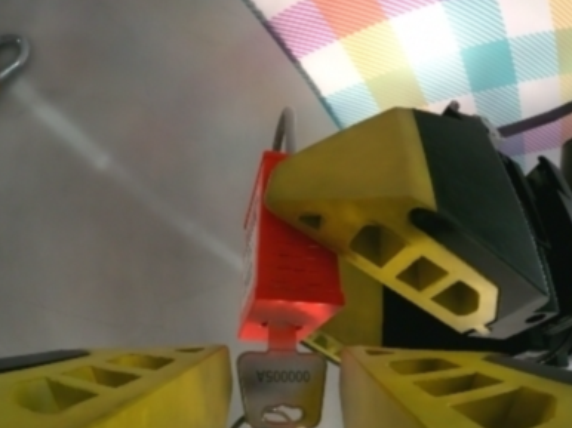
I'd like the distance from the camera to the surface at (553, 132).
about 0.410 metres
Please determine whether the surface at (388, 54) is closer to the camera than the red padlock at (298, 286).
no
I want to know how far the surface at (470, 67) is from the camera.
about 0.391 metres
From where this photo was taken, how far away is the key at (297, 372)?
about 0.068 metres
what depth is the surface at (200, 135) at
about 0.282 metres
